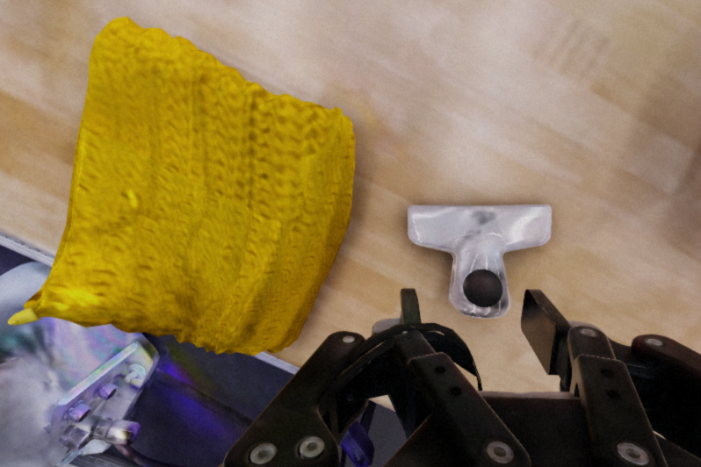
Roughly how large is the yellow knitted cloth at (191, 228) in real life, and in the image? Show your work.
Physical size: about 15.4 cm
Endpoints: (158, 336), (239, 73)
Size in pixels = sqrt((239 - 158)^2 + (336 - 73)^2) = 275 px
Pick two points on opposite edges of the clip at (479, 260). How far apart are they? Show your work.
Physical size: about 6.9 cm
Endpoints: (479, 205), (480, 318)
Size in pixels = sqrt((480 - 479)^2 + (318 - 205)^2) = 113 px
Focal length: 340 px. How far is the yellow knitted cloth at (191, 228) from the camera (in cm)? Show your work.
Depth = focal length * physical size / size in pixels = 340 * 15.4 / 275 = 19.0 cm
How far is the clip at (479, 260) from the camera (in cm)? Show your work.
Depth = focal length * physical size / size in pixels = 340 * 6.9 / 113 = 20.8 cm
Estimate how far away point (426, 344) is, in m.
0.112
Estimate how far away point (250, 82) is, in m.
0.168
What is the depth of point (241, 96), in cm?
16.3
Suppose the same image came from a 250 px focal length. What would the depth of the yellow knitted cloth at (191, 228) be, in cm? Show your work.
Depth = focal length * physical size / size in pixels = 250 * 15.4 / 275 = 14.0 cm
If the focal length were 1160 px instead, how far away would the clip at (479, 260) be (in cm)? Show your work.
Depth = focal length * physical size / size in pixels = 1160 * 6.9 / 113 = 70.8 cm
